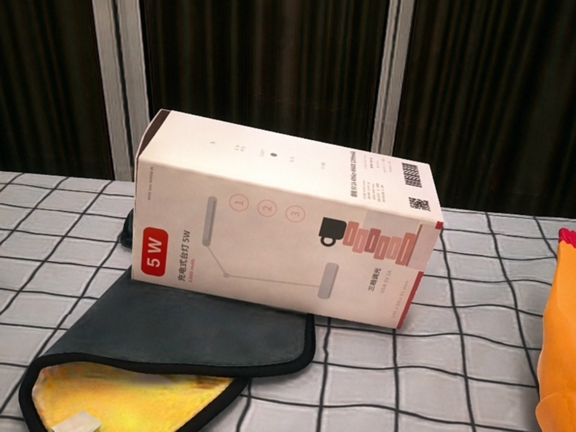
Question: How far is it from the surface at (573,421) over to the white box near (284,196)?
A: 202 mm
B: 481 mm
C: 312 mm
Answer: A: 202 mm

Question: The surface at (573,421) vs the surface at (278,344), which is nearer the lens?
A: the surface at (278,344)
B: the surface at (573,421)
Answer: B: the surface at (573,421)

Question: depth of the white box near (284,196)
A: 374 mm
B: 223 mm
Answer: A: 374 mm

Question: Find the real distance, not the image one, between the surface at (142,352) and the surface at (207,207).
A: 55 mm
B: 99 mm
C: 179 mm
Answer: B: 99 mm

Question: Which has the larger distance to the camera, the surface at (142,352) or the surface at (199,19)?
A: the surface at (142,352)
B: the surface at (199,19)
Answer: B: the surface at (199,19)

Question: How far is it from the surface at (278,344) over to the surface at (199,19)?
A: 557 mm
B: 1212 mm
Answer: A: 557 mm

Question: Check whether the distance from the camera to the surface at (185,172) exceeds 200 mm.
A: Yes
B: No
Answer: A: Yes

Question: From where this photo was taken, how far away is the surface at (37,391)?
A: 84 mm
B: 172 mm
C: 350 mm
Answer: C: 350 mm

